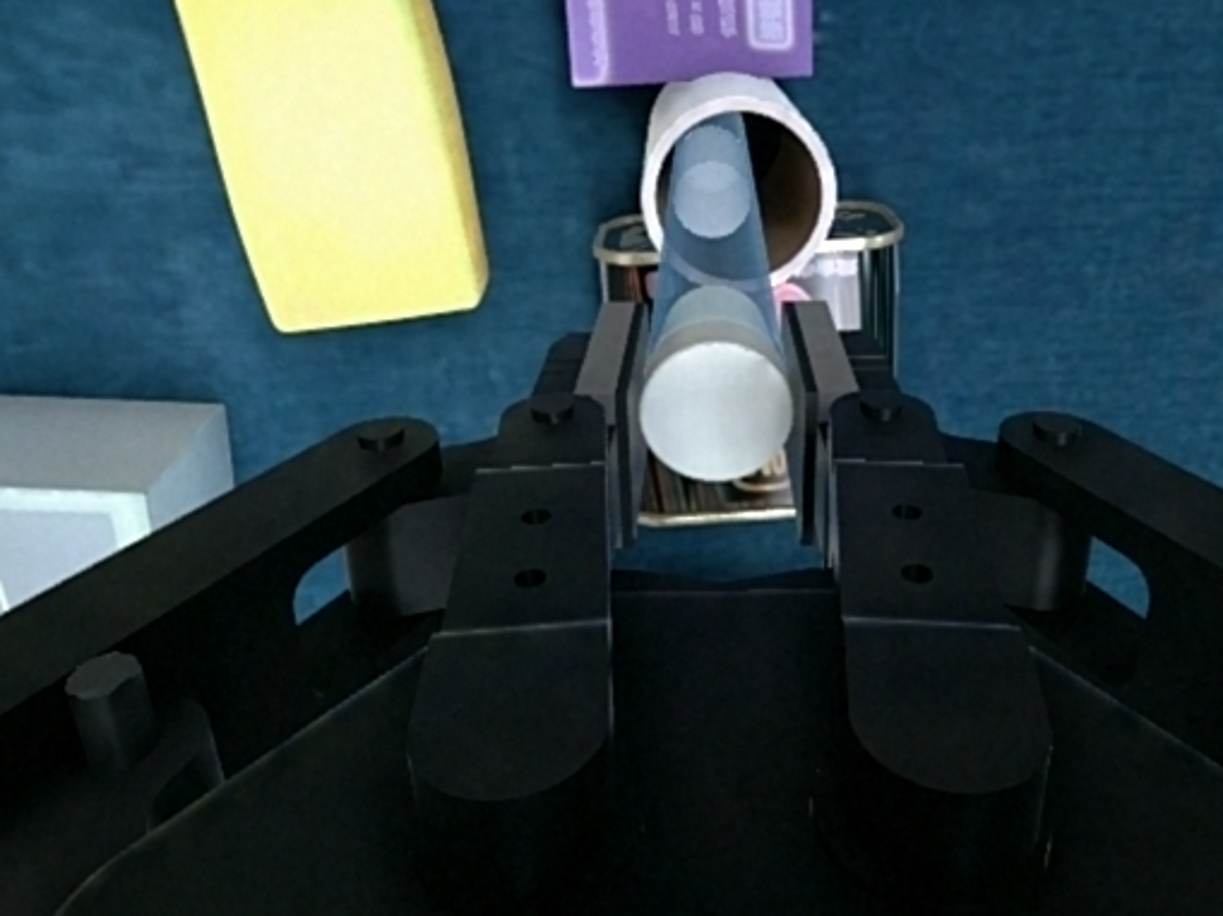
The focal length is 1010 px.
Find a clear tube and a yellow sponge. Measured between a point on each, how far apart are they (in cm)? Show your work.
Clear tube: pixel (693, 253), depth ≈ 16.8 cm
Yellow sponge: pixel (308, 143), depth ≈ 29.2 cm
Offset across the image ≈ 12.2 cm
Depth offset = 29.2 - 16.8 = 12.4 cm
Total distance = √(offset across the image² + depth offset²) = √(12.2² + 12.4²) = 17.4 cm
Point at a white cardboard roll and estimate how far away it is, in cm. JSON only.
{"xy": [810, 181], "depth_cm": 26.1}
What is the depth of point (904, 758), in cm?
5.8
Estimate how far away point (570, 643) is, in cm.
6.7
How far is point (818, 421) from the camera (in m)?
0.12
